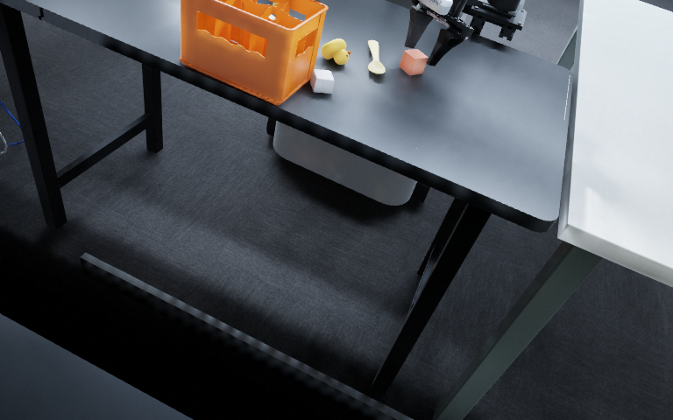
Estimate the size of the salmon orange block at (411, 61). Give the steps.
Real size ≈ 5.0 cm
Edge pixels: (401, 58), (425, 66)
Apparent size = √((425 - 401)² + (66 - 58)²) = 25 px
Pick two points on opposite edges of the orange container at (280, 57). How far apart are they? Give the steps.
Real size ≈ 21.9 cm
Edge pixels: (180, 52), (317, 52)
Apparent size = 317 - 180 = 137 px
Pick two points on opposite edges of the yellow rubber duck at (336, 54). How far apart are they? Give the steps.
Real size ≈ 4.4 cm
Edge pixels: (330, 42), (341, 64)
Apparent size = √((341 - 330)² + (64 - 42)²) = 25 px
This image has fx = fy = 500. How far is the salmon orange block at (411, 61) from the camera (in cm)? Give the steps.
Depth = focal length × real size / apparent size = 500 × 5.0 / 25 = 100.0 cm
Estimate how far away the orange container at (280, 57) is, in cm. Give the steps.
Depth = focal length × real size / apparent size = 500 × 21.9 / 137 = 79.9 cm
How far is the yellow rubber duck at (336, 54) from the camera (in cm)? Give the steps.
Depth = focal length × real size / apparent size = 500 × 4.4 / 25 = 88.0 cm
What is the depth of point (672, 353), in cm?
158.2
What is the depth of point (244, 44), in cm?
82.7
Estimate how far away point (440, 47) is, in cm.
91.3
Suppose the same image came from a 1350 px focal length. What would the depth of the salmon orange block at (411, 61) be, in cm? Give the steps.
Depth = focal length × real size / apparent size = 1350 × 5.0 / 25 = 270.0 cm
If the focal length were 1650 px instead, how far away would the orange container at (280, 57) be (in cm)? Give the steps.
Depth = focal length × real size / apparent size = 1650 × 21.9 / 137 = 263.8 cm
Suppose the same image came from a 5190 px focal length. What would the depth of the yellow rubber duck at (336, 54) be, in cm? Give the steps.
Depth = focal length × real size / apparent size = 5190 × 4.4 / 25 = 913.4 cm
